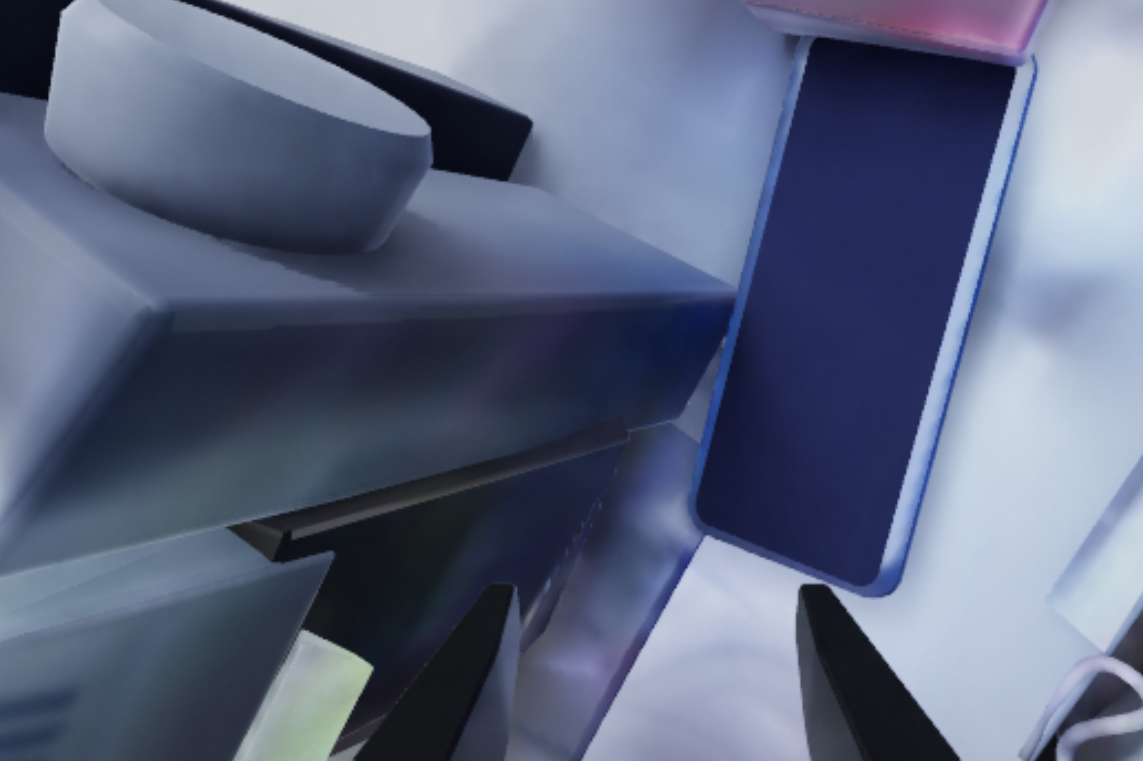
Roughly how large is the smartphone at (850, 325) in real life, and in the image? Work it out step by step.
True span ≈ 16.9 cm
Endpoints: (790, 568), (919, 50)
Apparent span = √((919 - 790)² + (568 - 50)²) = 534 px
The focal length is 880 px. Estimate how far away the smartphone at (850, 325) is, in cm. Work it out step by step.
Depth = focal length × true span / apparent span = 880 × 16.9 / 534 = 27.9 cm
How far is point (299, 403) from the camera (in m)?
0.16
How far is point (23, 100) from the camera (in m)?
0.18
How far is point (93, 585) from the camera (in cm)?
14.7
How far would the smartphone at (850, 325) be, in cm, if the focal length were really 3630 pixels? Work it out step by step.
Depth = focal length × true span / apparent span = 3630 × 16.9 / 534 = 114.9 cm
